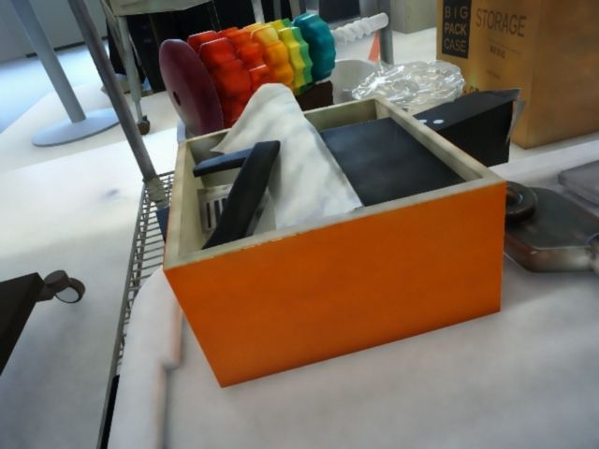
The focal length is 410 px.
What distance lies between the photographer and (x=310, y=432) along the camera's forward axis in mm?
157

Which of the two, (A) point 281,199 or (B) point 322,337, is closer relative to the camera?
(B) point 322,337

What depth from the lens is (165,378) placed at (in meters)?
0.19

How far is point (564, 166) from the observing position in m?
0.27

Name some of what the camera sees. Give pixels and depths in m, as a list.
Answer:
- orange box (293, 197): 0.189 m

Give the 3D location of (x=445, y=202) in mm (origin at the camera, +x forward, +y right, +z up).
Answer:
(154, 55, 8)

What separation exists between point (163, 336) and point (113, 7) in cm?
153.8

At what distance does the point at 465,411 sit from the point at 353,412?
0.139 ft

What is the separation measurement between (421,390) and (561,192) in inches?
7.11

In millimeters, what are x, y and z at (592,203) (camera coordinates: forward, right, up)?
(249, 179, 13)

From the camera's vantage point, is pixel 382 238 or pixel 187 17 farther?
pixel 187 17

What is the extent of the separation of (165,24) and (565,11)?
1669mm

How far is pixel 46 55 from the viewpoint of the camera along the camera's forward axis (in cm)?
155.5

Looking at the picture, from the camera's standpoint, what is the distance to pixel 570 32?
777 millimetres

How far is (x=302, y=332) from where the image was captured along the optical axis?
0.17 m

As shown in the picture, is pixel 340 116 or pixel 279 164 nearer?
pixel 279 164

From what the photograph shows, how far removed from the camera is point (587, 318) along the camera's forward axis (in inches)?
7.06

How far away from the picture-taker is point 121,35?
4.674 feet
